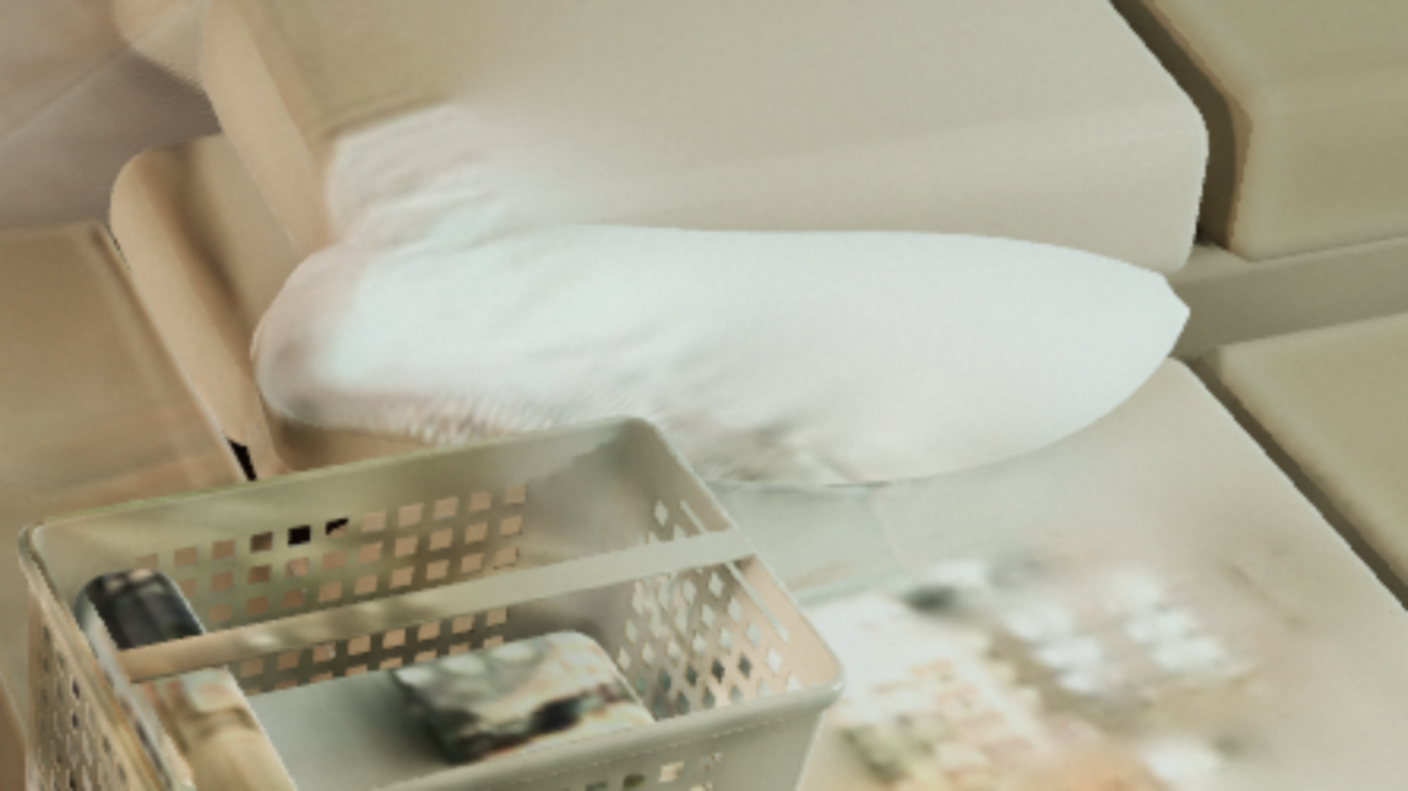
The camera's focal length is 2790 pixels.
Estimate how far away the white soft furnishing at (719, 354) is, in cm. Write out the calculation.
Real size ~ 20.1 cm
Endpoints: (716, 480), (722, 231)
Size in the image = sqrt((722 - 716)**2 + (480 - 231)**2) = 249 px
Depth = focal length * real size / size in the image = 2790 * 20.1 / 249 = 225.2 cm
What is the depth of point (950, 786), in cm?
206.2
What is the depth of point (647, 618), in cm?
190.9
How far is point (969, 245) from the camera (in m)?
2.358
